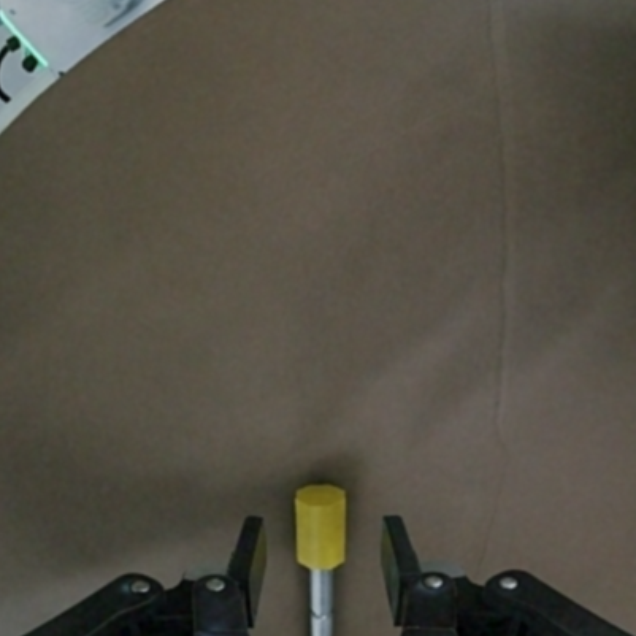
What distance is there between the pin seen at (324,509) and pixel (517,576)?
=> 0.087 metres.
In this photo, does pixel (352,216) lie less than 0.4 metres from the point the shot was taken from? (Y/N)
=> Y.
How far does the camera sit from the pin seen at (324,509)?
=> 0.165 metres.
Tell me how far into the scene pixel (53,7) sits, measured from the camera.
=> 0.210 metres.
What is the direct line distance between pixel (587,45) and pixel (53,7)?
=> 0.361 metres.
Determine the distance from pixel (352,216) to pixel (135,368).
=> 0.120 metres.
